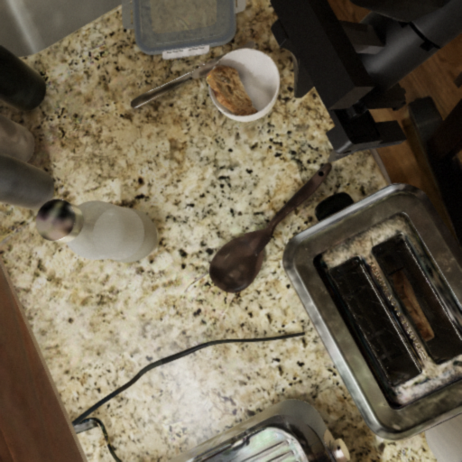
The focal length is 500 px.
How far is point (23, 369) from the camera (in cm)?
26.2
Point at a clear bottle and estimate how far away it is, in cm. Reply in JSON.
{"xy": [105, 231], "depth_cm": 59.7}
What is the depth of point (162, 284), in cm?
79.2
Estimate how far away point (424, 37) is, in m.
0.37
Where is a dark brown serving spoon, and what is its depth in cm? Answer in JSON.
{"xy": [245, 253], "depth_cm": 77.4}
